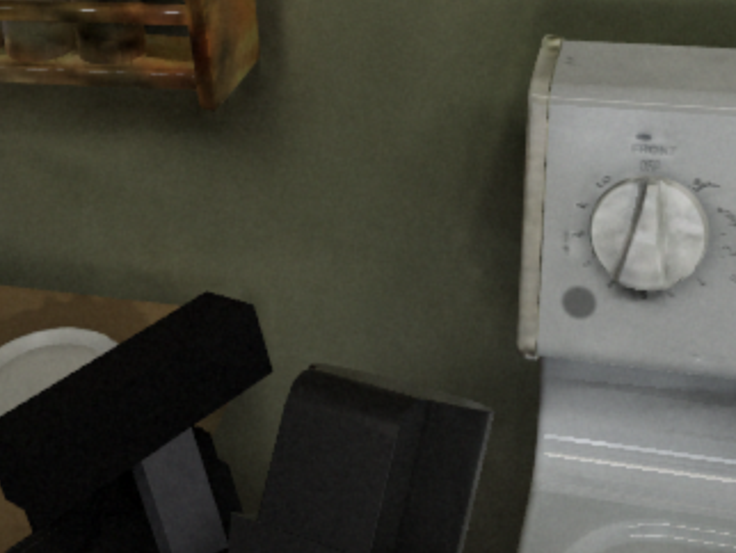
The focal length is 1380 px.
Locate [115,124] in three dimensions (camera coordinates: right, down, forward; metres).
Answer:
(-0.164, -0.099, 0.885)

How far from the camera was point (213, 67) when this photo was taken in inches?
29.36

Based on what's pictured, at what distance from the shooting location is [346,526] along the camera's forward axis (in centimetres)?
38.3

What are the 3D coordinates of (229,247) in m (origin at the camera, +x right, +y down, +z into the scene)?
(-0.093, -0.019, 0.922)

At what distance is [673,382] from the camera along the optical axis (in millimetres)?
747

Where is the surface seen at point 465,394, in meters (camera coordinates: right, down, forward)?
(0.064, 0.077, 0.946)

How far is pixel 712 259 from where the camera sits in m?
0.652

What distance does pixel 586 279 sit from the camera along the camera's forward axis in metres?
0.670

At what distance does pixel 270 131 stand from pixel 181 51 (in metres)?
0.082

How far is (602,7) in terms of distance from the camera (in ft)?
2.484

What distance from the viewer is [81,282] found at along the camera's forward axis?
38.35 inches

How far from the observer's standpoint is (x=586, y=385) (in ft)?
2.501

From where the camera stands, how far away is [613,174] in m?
0.652
